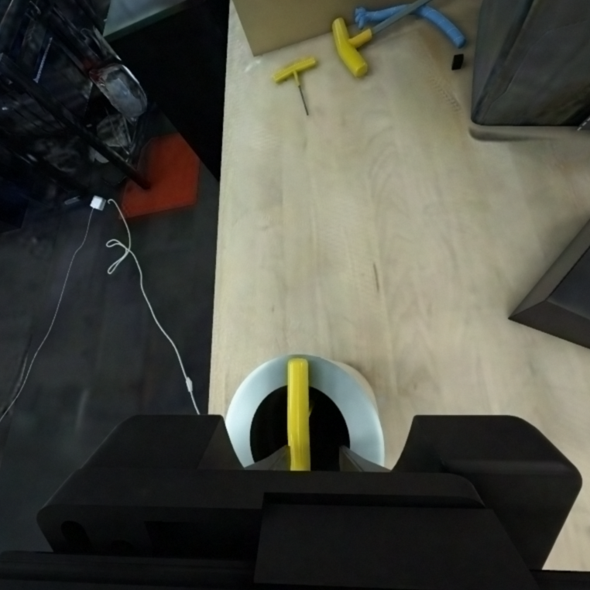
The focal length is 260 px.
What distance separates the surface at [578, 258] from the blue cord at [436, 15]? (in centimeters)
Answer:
42.5 cm
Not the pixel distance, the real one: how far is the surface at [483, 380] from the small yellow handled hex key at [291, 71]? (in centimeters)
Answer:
54.9 cm
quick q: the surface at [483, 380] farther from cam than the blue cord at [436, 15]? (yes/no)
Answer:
no
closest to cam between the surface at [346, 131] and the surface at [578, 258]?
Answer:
the surface at [578, 258]
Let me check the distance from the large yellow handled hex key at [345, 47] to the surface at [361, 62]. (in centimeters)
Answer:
4.8 cm
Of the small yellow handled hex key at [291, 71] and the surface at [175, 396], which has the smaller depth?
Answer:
the small yellow handled hex key at [291, 71]
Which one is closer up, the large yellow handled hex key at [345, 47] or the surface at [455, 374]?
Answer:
the surface at [455, 374]
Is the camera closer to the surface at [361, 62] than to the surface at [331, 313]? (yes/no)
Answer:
no
